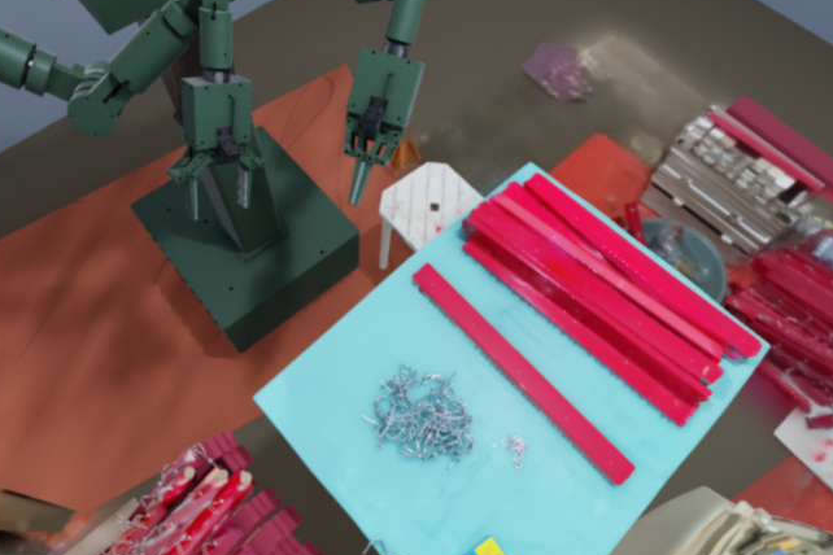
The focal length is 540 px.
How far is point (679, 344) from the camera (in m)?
0.87
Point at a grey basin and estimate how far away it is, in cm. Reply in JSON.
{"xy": [706, 256], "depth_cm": 199.4}
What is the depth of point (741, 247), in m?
1.94
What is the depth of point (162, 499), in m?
1.03
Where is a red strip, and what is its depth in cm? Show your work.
Location: (675, 413)
Opposite edges: (465, 242), (686, 419)
Size in pixels = √((686 − 465)² + (419 − 242)²) = 283 px
Actual size ≈ 45.4 cm
Depth = focal length × actual size / size in pixels = 540 × 45.4 / 283 = 86.6 cm
